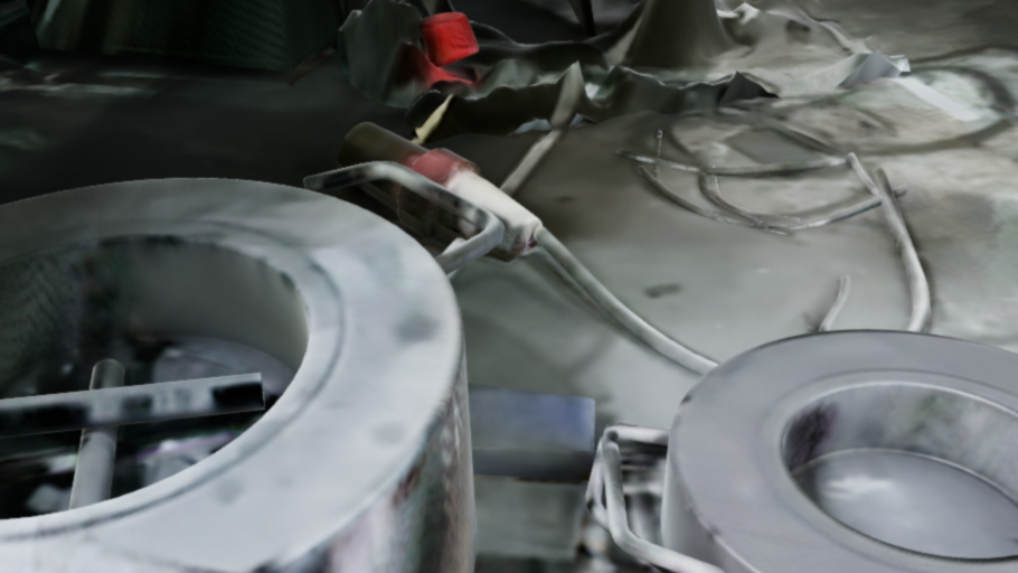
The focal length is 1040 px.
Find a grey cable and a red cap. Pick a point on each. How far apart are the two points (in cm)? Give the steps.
Grey cable: pixel (628, 320), depth ~ 76.9 cm
Red cap: pixel (449, 39), depth ~ 110.1 cm
Difference across the image ~ 36.0 cm
Depth difference = 110.1 - 76.9 = 33.2 cm
Distance = sqrt(difference across the image**2 + depth difference**2) = sqrt(36.0**2 + 33.2**2) = 49.0 cm
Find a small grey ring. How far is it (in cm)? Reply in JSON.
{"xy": [810, 459], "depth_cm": 64.9}
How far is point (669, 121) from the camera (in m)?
1.064
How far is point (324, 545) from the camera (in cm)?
42.7
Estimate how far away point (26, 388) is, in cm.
64.3
